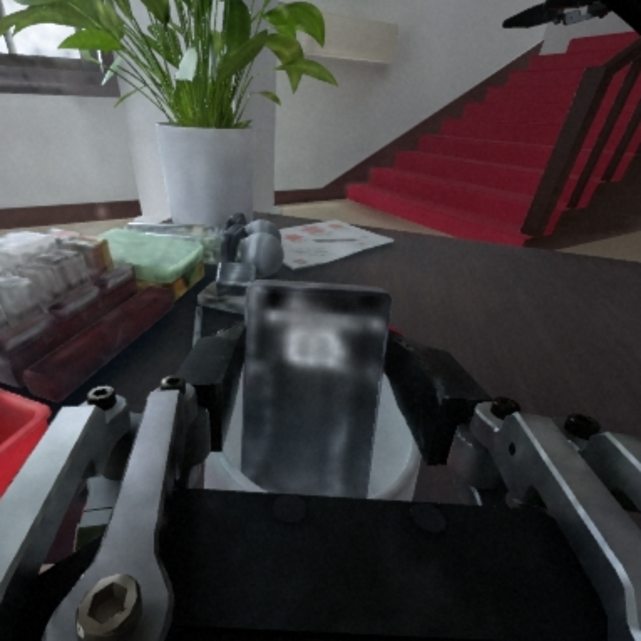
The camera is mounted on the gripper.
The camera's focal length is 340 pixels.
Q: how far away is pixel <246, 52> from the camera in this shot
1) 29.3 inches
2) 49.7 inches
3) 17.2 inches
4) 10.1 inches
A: 3
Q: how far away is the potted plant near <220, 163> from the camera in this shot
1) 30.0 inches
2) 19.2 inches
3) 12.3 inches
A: 2
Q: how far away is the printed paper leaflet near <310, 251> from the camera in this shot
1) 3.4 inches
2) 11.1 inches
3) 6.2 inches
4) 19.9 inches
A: 4
